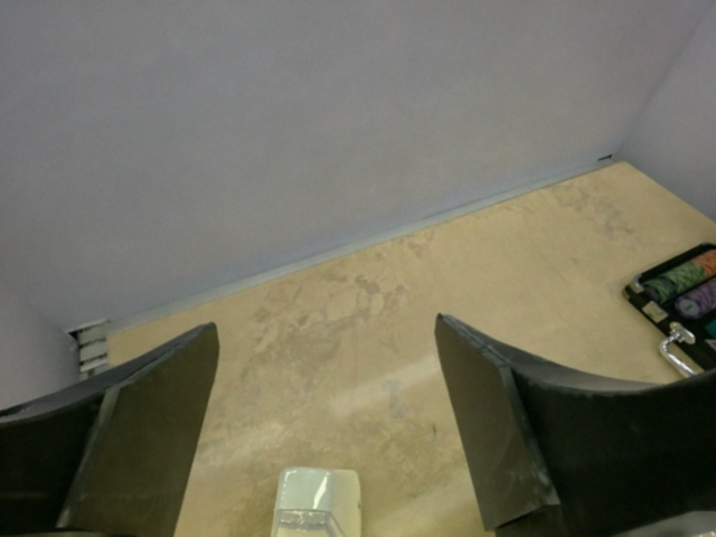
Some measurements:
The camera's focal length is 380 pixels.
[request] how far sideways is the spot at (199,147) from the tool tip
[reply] 15.9 centimeters to the left
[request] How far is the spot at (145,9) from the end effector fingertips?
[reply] approximately 37.5 centimeters
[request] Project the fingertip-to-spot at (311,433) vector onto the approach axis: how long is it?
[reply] approximately 9.2 centimeters
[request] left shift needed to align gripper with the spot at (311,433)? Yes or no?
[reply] yes
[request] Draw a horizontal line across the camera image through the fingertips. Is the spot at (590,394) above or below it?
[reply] below
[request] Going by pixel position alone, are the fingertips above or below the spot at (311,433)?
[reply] above
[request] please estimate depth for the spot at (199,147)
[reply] approximately 46.2 centimeters
